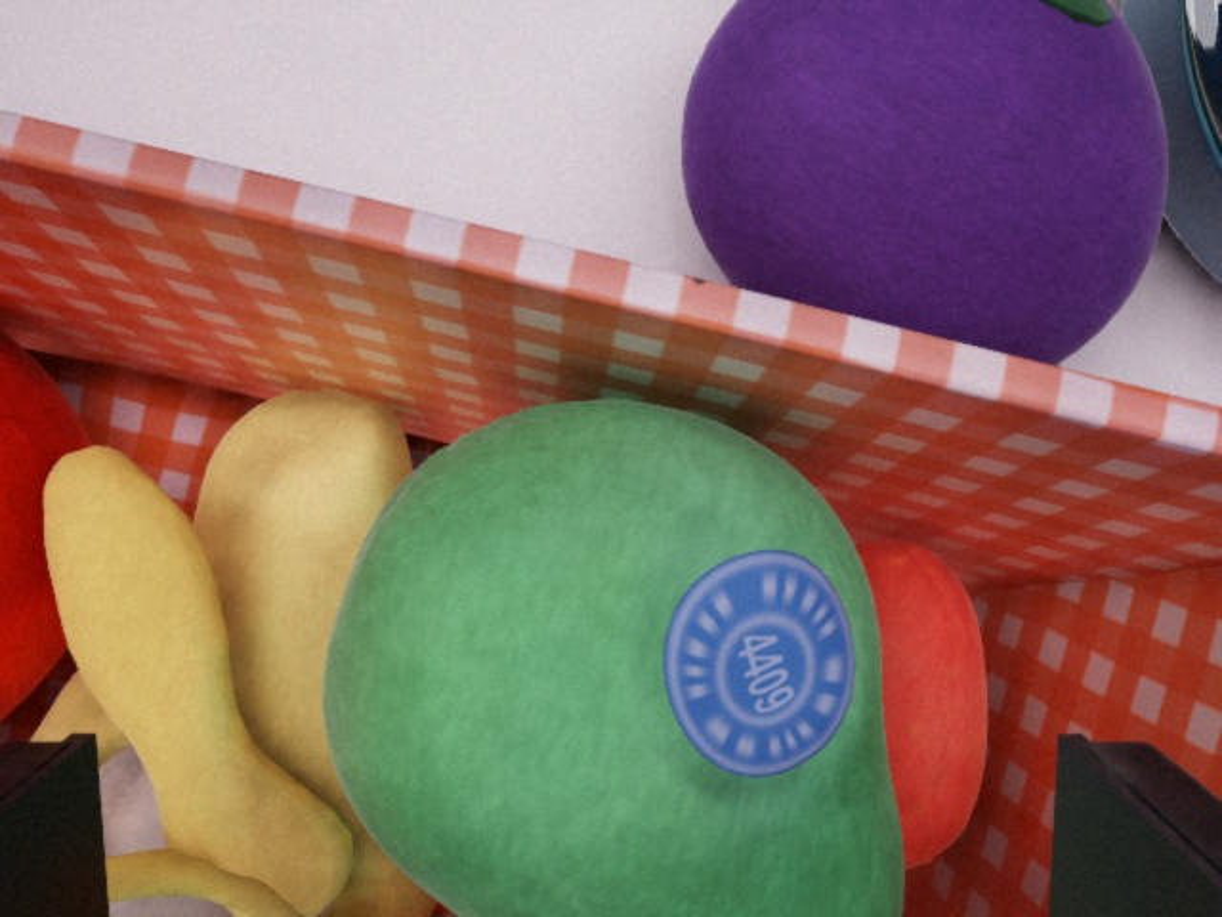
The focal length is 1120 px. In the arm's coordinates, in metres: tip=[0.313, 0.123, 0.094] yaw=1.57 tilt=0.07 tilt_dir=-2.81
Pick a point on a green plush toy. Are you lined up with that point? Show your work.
Green plush toy: at (726, 684)
Spot straight below the gripper: (587, 799)
Gap right in the image ≈ 0.013 m
Gap up in the image ≈ 0.009 m
Image right, in the arm's axes = (cos(yaw), sin(yaw)) = (cos(1.57), sin(1.57)) = (0.001, 1.000)
Image up, in the arm's axes = (-sin(yaw), cos(yaw)) = (-1.000, 0.001)
Move = gap right × image right + gap up × image up = 0.013 × (0.001, 1.000) + 0.009 × (-1.000, 0.001) = (-0.009, 0.013) m
Goal = tip + move = (0.313, 0.123) + (-0.009, 0.013) = (0.304, 0.136) m
Length of the move = √((-0.009)² + 0.013²) = 0.016 m
Lined up (within 0.02 m)? 0.016 < 0.02, so yes
